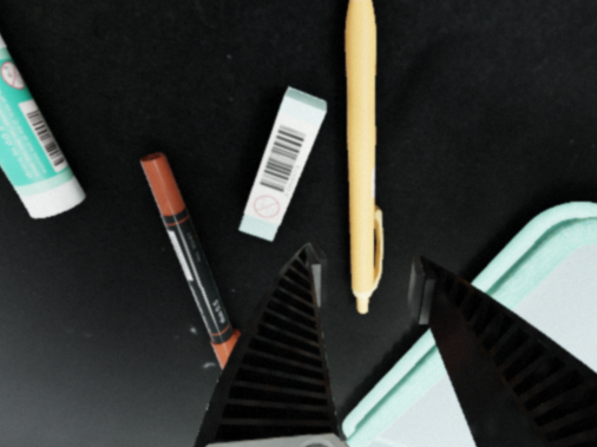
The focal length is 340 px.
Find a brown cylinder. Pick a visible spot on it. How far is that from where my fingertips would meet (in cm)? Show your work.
Where the fingertips would meet: pixel (347, 269), depth ~ 9.8 cm
Brown cylinder: pixel (168, 188), depth ~ 13.6 cm
Ahead = object depth - fingertip depth = 13.6 - 9.8 = 3.8 cm
Right of the fingertips ~ -6.9 cm
Down from the fingertips ~ -2.2 cm
Total distance = sqrt(ahead**2 + right**2 + down**2) = sqrt(3.8**2 + (-6.9)**2 + (-2.2)**2) = 8.2 cm
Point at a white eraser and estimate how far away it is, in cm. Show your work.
Pixel: (266, 222)
Edges: (255, 235), (308, 94)
Size in the image = sqrt((308 - 255)**2 + (235 - 94)**2) = 151 px
Actual size ~ 6.0 cm
Depth = focal length * actual size / size in the image = 340 * 6.0 / 151 = 13.5 cm
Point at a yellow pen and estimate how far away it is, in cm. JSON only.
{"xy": [362, 68], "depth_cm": 11.1}
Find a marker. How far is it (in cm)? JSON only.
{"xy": [201, 284], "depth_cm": 15.6}
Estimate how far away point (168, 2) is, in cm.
11.4
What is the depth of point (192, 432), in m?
0.231
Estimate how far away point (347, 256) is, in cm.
16.0
